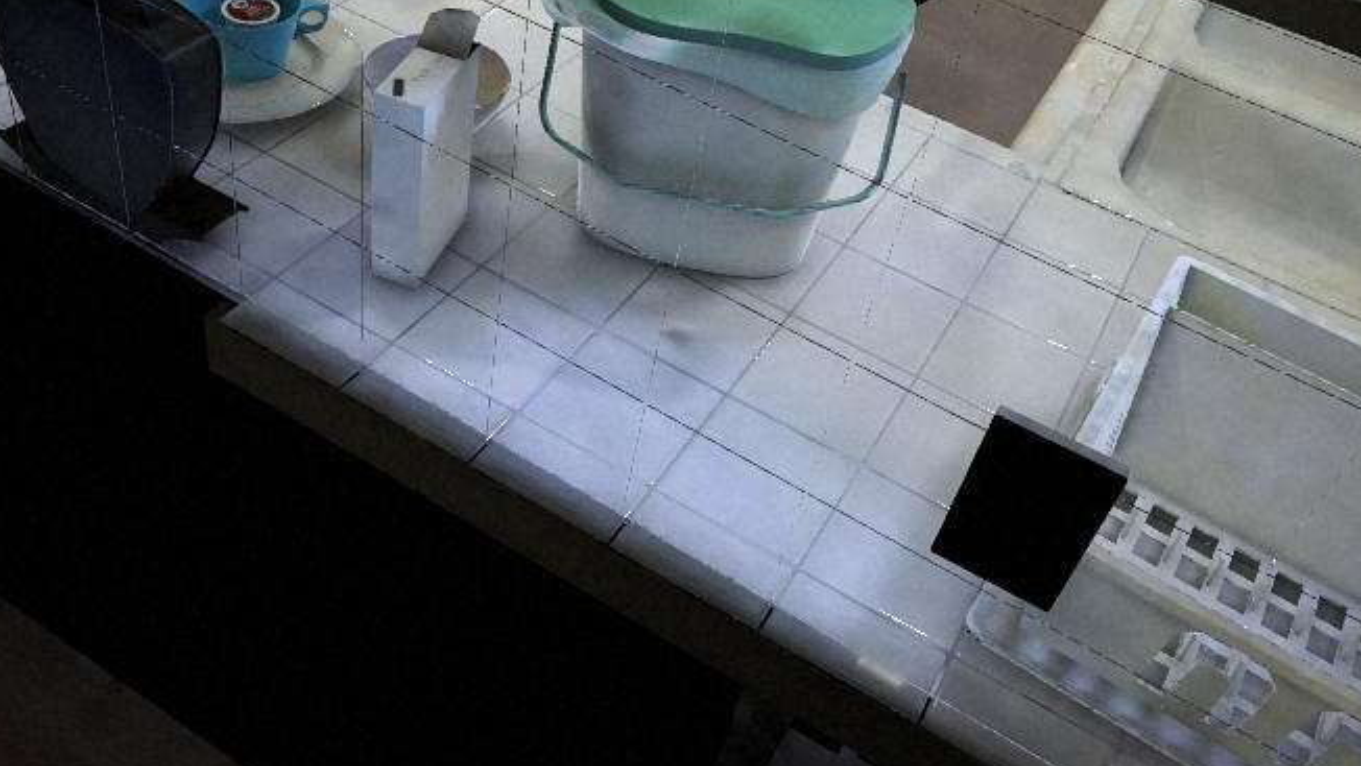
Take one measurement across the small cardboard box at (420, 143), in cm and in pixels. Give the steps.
True size ≈ 20.7 cm
Endpoints: (409, 285), (432, 12)
Apparent size = √((432 − 409)² + (285 − 12)²) = 274 px
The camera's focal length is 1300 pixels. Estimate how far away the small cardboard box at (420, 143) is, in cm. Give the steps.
Distance from the camera = focal length × true size ÷ apparent size = 1300 × 20.7 ÷ 274 = 98.2 cm
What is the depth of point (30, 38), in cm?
93.0
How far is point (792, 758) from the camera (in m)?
1.783
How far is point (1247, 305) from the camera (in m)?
0.954
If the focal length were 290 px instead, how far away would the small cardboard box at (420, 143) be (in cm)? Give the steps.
Distance from the camera = focal length × true size ÷ apparent size = 290 × 20.7 ÷ 274 = 21.9 cm
